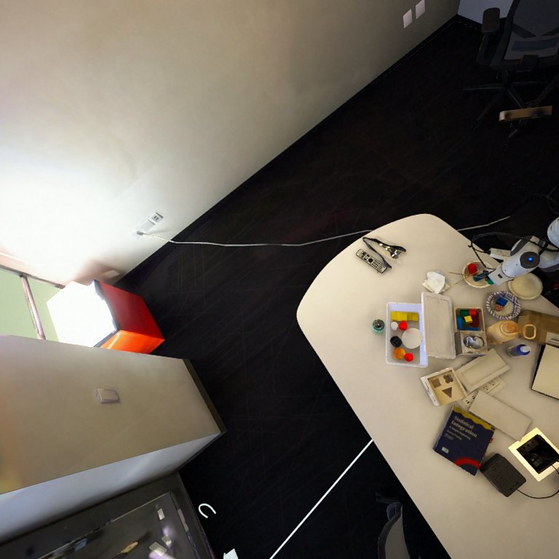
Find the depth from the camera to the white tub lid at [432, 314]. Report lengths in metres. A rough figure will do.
Close to 1.6 m.
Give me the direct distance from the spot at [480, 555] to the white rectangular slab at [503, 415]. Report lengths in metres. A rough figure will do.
roughly 0.6 m
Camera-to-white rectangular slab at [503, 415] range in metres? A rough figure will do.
1.5 m or so.
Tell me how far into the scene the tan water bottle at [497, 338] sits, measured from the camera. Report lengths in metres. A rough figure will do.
Maybe 1.5 m.
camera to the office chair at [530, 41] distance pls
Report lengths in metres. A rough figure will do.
I'd say 2.1 m.
